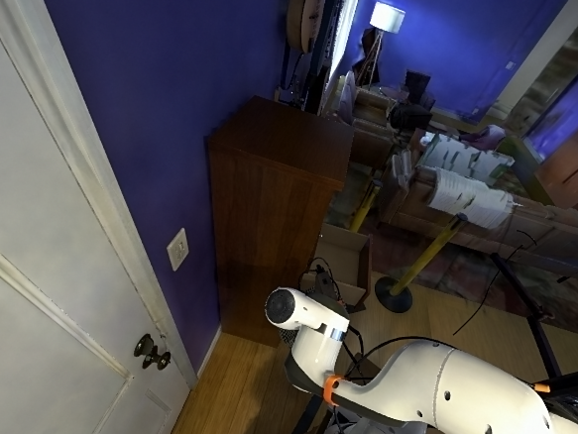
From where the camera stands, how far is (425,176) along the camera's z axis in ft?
7.168

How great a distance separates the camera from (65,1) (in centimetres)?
33.7

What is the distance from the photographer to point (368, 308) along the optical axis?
6.797 feet

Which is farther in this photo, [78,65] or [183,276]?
[183,276]

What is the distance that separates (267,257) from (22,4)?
884 mm

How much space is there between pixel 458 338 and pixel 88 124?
259.5cm

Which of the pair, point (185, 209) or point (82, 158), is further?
point (185, 209)

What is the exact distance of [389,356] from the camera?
72.39 inches

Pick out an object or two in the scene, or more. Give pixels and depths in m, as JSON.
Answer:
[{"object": "wooden cabinet", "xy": [260, 179], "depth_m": 0.796}, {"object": "barrier post", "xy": [390, 286], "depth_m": 2.192}, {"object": "long dark blue instrument", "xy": [328, 11], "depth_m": 1.259}, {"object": "light switch", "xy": [176, 249], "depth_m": 0.812}]

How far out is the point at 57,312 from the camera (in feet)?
1.619

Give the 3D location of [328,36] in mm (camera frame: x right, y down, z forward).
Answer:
(236, -1005, 1392)

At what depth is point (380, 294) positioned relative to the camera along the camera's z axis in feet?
7.036

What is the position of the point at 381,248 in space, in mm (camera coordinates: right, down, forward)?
(967, 316, 2524)

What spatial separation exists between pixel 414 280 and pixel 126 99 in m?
2.497

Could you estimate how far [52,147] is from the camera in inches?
15.13

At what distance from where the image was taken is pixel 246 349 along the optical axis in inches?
69.78

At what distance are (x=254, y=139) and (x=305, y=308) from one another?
0.515 m

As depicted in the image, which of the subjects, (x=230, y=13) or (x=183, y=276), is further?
(x=183, y=276)
